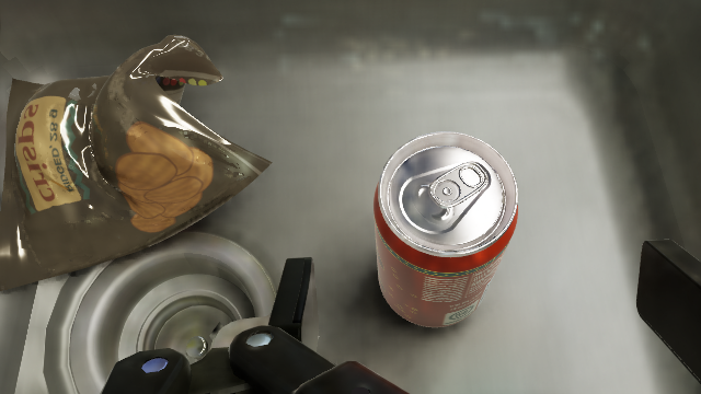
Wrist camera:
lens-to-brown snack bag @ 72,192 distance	31.4 cm
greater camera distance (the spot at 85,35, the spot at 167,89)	The spot at 85,35
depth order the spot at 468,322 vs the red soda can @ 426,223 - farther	The spot at 468,322
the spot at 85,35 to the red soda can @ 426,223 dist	25.8 cm
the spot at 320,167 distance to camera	35.6 cm
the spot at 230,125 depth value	36.9 cm
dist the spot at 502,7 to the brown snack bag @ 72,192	26.4 cm
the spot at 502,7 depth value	35.4 cm
